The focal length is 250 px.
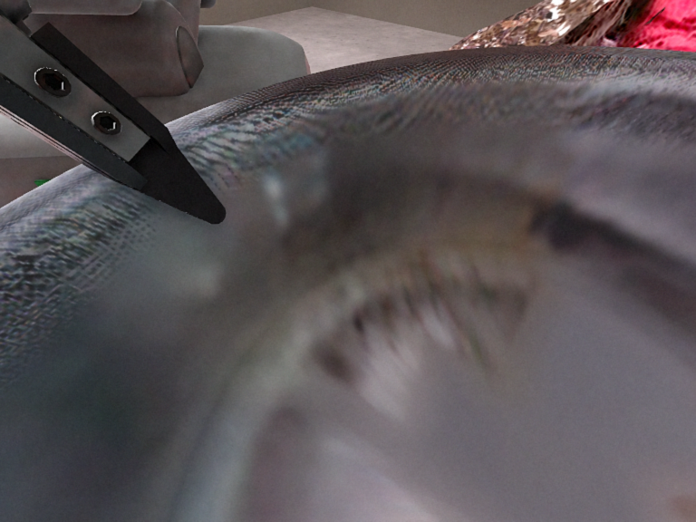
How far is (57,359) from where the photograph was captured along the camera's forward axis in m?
0.073

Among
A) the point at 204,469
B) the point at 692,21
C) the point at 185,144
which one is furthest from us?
the point at 692,21

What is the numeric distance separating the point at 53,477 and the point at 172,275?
65 millimetres

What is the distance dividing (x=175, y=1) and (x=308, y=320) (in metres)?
0.561

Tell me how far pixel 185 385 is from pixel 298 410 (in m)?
0.053

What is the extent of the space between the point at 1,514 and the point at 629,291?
0.274 meters

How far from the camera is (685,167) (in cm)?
11.5

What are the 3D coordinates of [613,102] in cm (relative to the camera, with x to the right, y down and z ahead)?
(11.9, -7.1, 11.3)

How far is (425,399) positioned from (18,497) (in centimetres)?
14.0

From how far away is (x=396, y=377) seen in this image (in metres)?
0.132

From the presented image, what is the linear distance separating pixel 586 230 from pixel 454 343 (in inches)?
4.11

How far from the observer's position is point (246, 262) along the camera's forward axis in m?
0.119

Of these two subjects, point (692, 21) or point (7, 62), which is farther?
point (692, 21)

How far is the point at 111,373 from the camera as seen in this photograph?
85mm

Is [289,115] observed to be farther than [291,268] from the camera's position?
No

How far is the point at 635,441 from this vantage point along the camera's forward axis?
0.383 ft

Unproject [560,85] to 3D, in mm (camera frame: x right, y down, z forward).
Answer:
(97, -80, 114)

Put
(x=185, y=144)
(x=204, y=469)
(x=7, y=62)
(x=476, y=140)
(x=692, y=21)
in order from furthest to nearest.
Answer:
1. (x=692, y=21)
2. (x=476, y=140)
3. (x=204, y=469)
4. (x=185, y=144)
5. (x=7, y=62)

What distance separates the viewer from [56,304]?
71 millimetres

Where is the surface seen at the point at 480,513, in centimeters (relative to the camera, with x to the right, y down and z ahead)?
(5.5, 10.5, 10.4)

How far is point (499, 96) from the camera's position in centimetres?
11.8

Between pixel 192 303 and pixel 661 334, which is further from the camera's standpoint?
pixel 661 334

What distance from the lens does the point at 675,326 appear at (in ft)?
0.458
